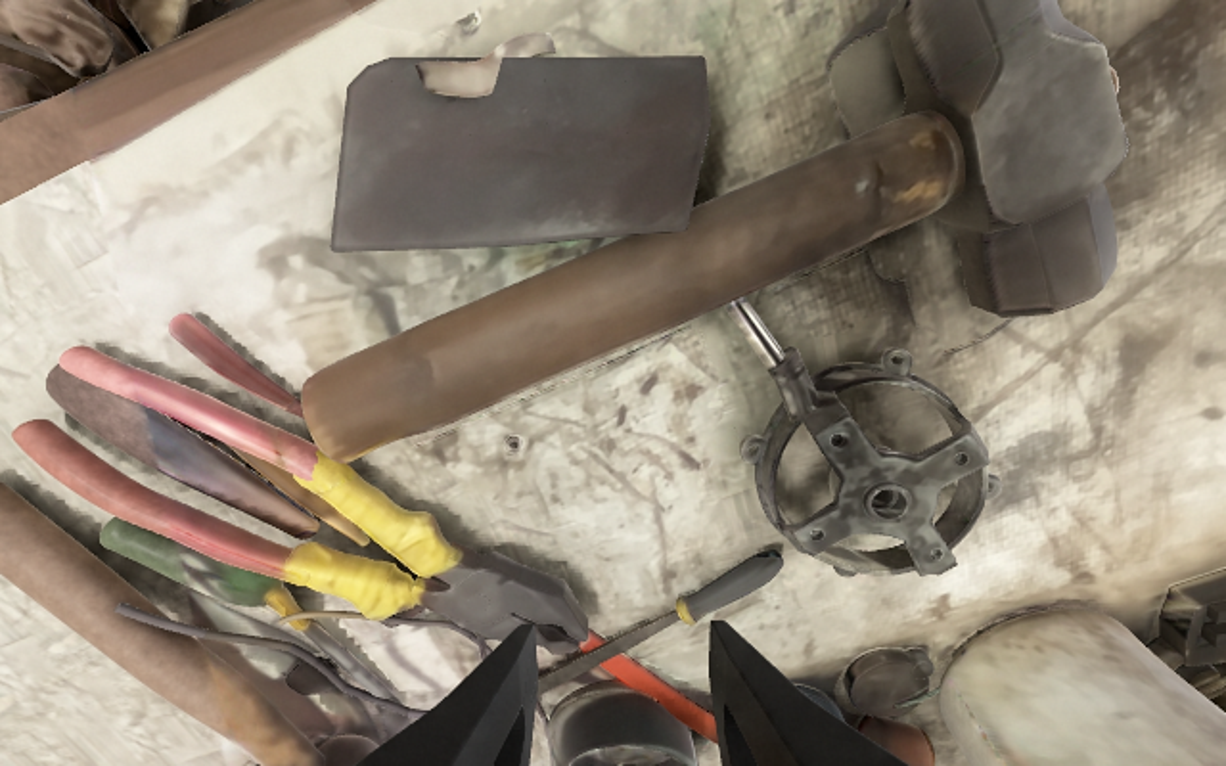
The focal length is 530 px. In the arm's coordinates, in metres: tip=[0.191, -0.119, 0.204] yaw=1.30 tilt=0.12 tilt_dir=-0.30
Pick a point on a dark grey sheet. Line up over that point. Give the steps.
Dark grey sheet: at (405, 142)
Where the gripper would land: (619, 398)
Offset right in the picture ≈ -0.069 m
Offset up in the picture ≈ 0.100 m
Picture right, in the arm's axes = (cos(yaw), sin(yaw)) = (cos(1.30), sin(1.30)) = (0.267, 0.964)
Picture up, in the arm's axes = (-sin(yaw), cos(yaw)) = (-0.964, 0.267)
Move = offset right × picture right + offset up × picture up = -0.069 × (0.267, 0.964) + 0.100 × (-0.964, 0.267) = (-0.115, -0.040) m
New position = tip + move = (0.191, -0.119) + (-0.115, -0.040) = (0.076, -0.159) m
Distance to move = √((-0.115)² + (-0.040)²) = 0.122 m
Lined up to begin with (within 0.02 m)? 0.122 ≥ 0.02, so no
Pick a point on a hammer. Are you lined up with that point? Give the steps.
Hammer: at (1010, 159)
Where the gripper would land: (619, 398)
Offset right in the picture ≈ 0.115 m
Offset up in the picture ≈ 0.090 m
Picture right, in the arm's axes = (cos(yaw), sin(yaw)) = (cos(1.30), sin(1.30)) = (0.267, 0.964)
Picture up, in the arm's axes = (-sin(yaw), cos(yaw)) = (-0.964, 0.267)
Move = offset right × picture right + offset up × picture up = 0.115 × (0.267, 0.964) + 0.090 × (-0.964, 0.267) = (-0.056, 0.135) m
New position = tip + move = (0.191, -0.119) + (-0.056, 0.135) = (0.135, 0.016) m
Distance to move = √((-0.056)² + 0.135²) = 0.146 m
Lined up (within 0.02 m)? 0.146 ≥ 0.02, so no
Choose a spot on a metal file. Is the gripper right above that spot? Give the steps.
Metal file: at (761, 562)
Where the gripper would land: (619, 398)
Offset right in the picture ≈ 0.065 m
Offset up in the picture ≈ -0.080 m
Picture right, in the arm's axes = (cos(yaw), sin(yaw)) = (cos(1.30), sin(1.30)) = (0.267, 0.964)
Picture up, in the arm's axes = (-sin(yaw), cos(yaw)) = (-0.964, 0.267)
Move = offset right × picture right + offset up × picture up = 0.065 × (0.267, 0.964) + (-0.080) × (-0.964, 0.267) = (0.094, 0.041) m
New position = tip + move = (0.191, -0.119) + (0.094, 0.041) = (0.285, -0.078) m
Distance to move = √(0.094² + 0.041²) = 0.103 m
Lined up (within 0.02 m)? 0.103 ≥ 0.02, so no
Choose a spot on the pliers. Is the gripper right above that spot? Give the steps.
Pliers: at (468, 590)
Where the gripper would land: (619, 398)
Offset right in the picture ≈ -0.069 m
Offset up in the picture ≈ -0.084 m
Picture right, in the arm's axes = (cos(yaw), sin(yaw)) = (cos(1.30), sin(1.30)) = (0.267, 0.964)
Picture up, in the arm's axes = (-sin(yaw), cos(yaw)) = (-0.964, 0.267)
Move = offset right × picture right + offset up × picture up = -0.069 × (0.267, 0.964) + (-0.084) × (-0.964, 0.267) = (0.063, -0.089) m
New position = tip + move = (0.191, -0.119) + (0.063, -0.089) = (0.254, -0.208) m
Distance to move = √(0.063² + (-0.089)²) = 0.109 m
Lined up (within 0.02 m)? 0.109 ≥ 0.02, so no
